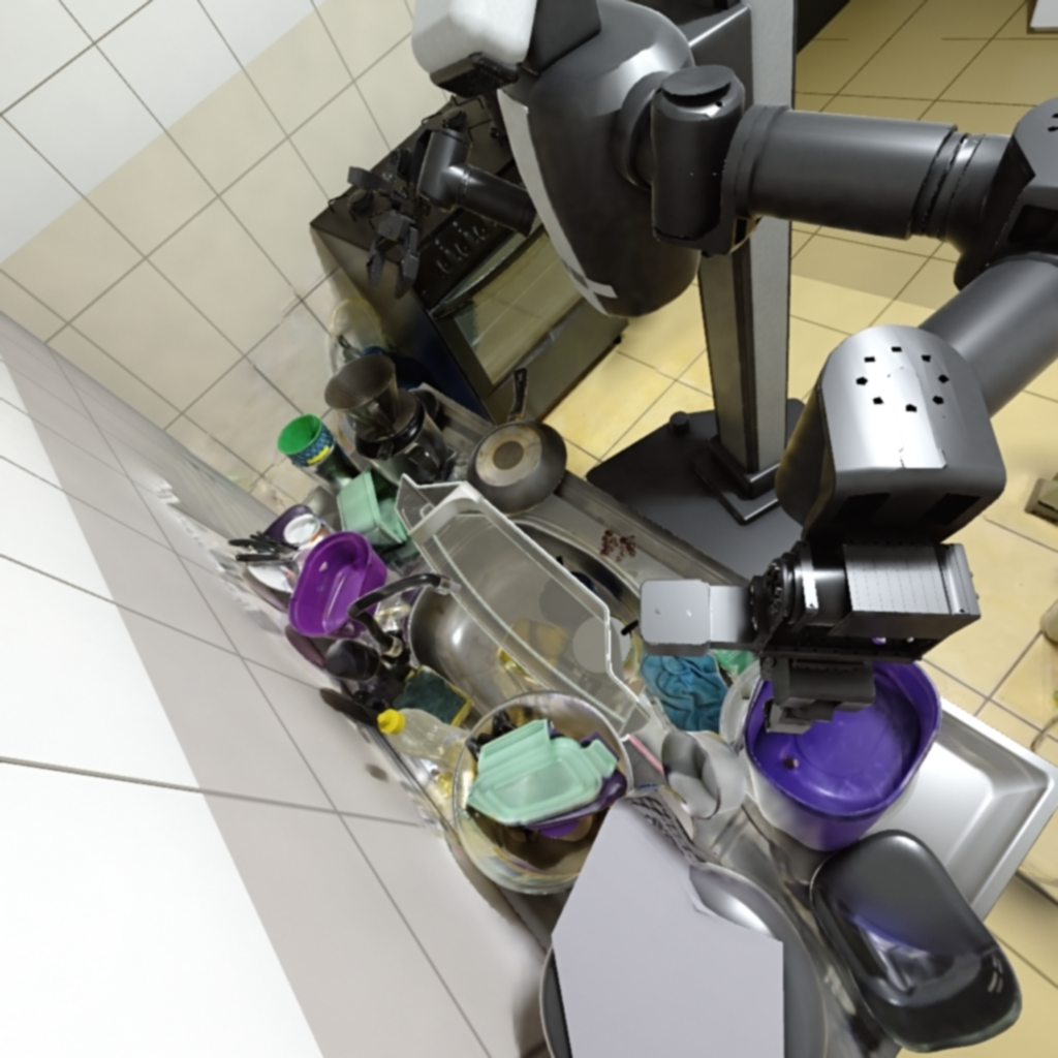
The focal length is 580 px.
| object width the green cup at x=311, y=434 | 3.6 in |
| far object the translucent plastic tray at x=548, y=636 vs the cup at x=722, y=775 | The translucent plastic tray |
